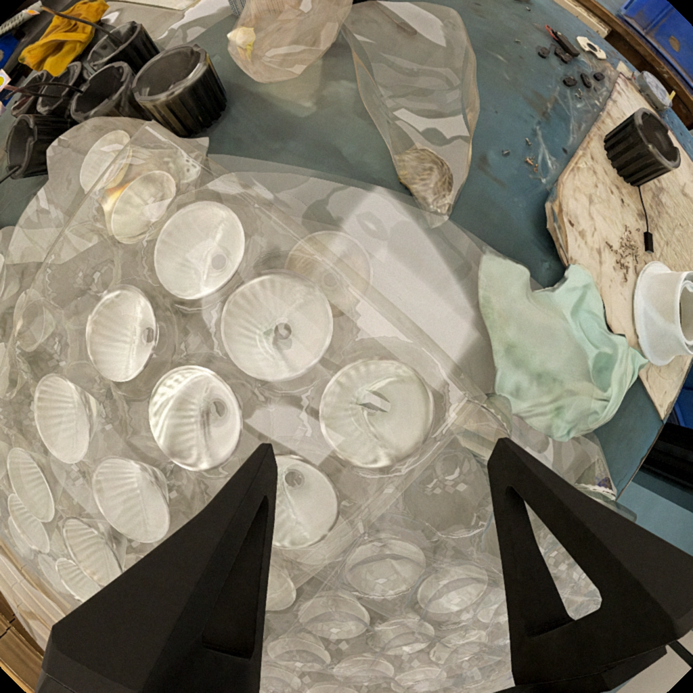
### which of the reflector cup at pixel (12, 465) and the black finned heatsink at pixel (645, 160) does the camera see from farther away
the black finned heatsink

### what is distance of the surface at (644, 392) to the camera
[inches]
about 8.0 inches

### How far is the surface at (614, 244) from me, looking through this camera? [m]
about 0.198 metres

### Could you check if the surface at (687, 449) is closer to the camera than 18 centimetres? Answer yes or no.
no

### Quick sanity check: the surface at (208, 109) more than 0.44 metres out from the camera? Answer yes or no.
no

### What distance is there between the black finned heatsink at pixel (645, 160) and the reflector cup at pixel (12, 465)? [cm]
about 51.8 centimetres

